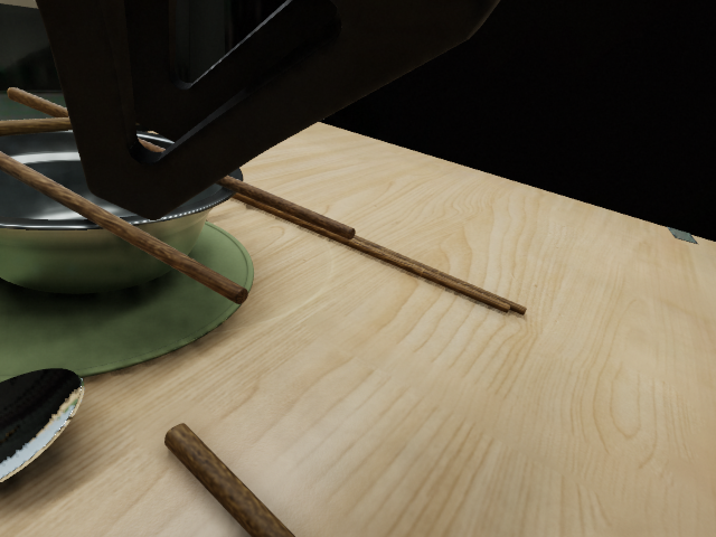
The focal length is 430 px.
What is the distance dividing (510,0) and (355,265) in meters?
1.307

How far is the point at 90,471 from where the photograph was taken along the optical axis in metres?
0.127

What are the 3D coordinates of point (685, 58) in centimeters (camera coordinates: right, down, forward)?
(81.6, -52.3, 107.6)

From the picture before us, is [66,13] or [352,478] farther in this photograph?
[352,478]

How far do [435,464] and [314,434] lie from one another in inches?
1.71

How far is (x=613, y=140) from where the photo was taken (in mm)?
1202

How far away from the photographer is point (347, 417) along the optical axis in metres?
0.161

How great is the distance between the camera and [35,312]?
0.179m

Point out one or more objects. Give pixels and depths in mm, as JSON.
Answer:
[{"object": "brown wooden chopstick", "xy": [210, 282], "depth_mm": 123}]

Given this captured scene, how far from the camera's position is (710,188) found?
1124 millimetres

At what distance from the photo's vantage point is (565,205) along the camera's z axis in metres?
0.474

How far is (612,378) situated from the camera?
21.1 centimetres

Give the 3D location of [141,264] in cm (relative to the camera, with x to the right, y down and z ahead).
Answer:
(-9.2, -0.2, 18.4)

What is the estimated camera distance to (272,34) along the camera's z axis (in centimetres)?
10.6

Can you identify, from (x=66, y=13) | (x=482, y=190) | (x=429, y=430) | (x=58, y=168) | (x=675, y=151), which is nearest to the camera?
(x=66, y=13)

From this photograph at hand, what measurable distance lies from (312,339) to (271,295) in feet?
0.129

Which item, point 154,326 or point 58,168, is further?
point 58,168

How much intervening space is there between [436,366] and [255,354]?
0.081 m
